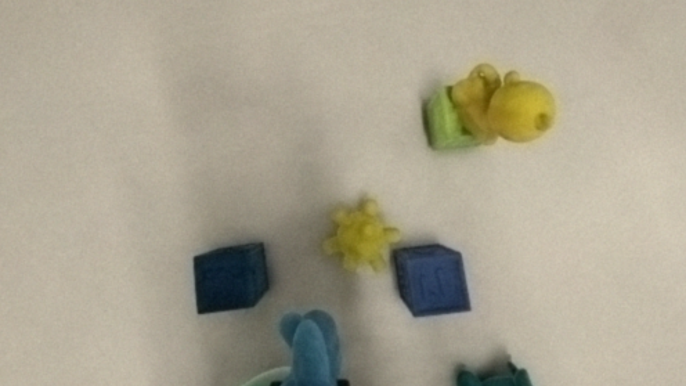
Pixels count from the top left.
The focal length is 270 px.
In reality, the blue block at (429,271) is 7 centimetres wide.
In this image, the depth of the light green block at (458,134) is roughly 26 centimetres.
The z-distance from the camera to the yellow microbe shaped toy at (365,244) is 25 centimetres.
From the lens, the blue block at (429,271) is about 25 centimetres away.
